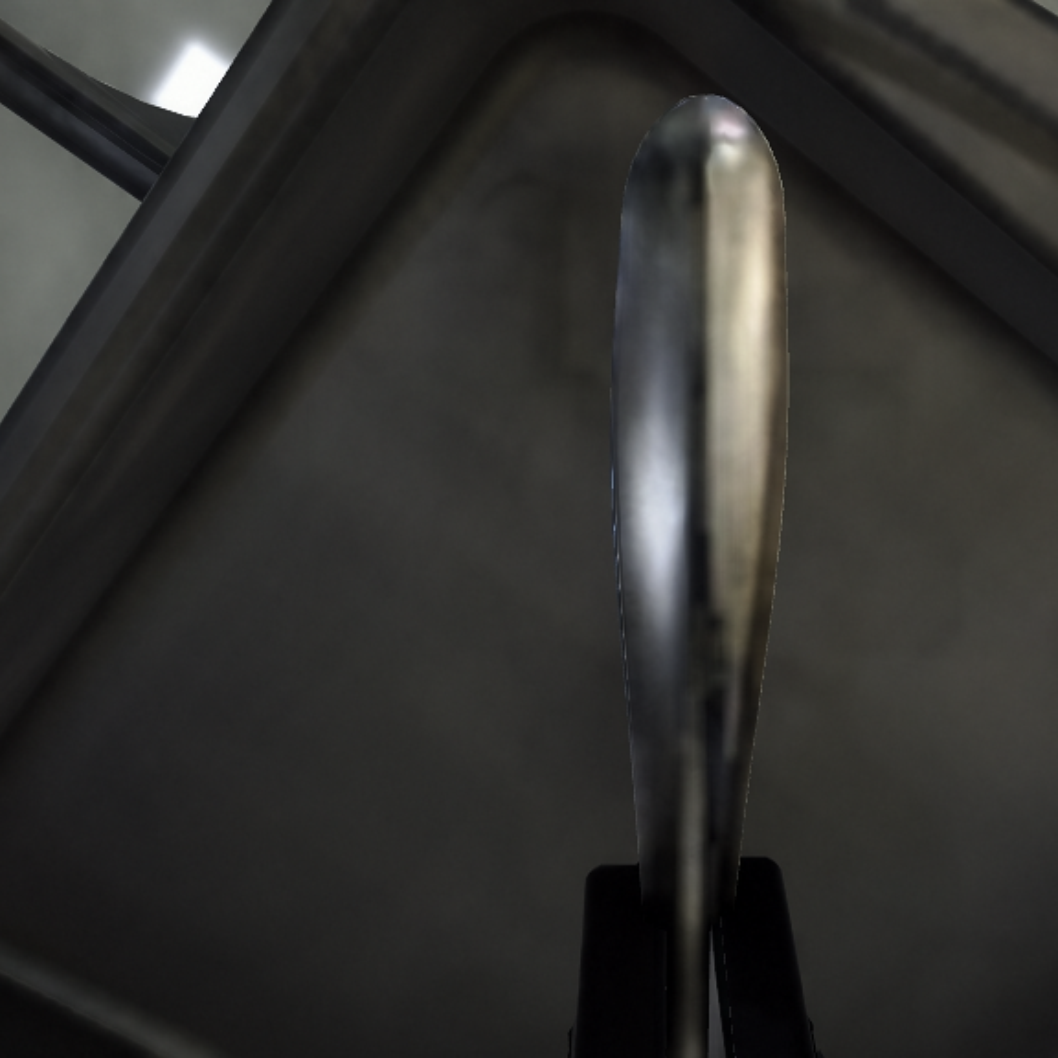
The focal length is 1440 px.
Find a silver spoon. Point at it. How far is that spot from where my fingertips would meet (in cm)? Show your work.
Where the fingertips would meet: at (682, 942), depth ≈ 13.9 cm
Silver spoon: at (680, 496), depth ≈ 10.9 cm
Ahead = object depth - fingertip depth = 10.9 - 13.9 = -3.0 cm
Right of the fingertips ≈ -0.1 cm
Down from the fingertips ≈ -4.2 cm
Distance = √(ahead² + right² + down²) = √((-3.0)² + (-0.1)² + (-4.2)²) = 5.2 cm
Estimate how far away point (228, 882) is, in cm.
22.7
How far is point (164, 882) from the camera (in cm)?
22.7
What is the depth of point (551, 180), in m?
0.176
